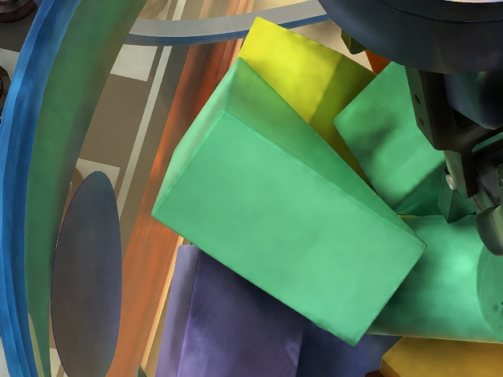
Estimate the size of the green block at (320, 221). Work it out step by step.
Physical span ≈ 8.0 cm
Endpoints: (187, 130), (404, 279)
Span in pixels = √((404 − 187)² + (279 − 130)²) = 263 px
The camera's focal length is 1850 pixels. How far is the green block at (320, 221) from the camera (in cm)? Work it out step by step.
Distance = focal length × physical span ÷ span in pixels = 1850 × 8.0 ÷ 263 = 56.3 cm
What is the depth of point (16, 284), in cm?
45.5
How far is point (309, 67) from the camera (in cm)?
56.4
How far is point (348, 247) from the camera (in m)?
0.53
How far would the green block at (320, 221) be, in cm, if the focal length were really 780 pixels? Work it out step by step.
Distance = focal length × physical span ÷ span in pixels = 780 × 8.0 ÷ 263 = 23.7 cm
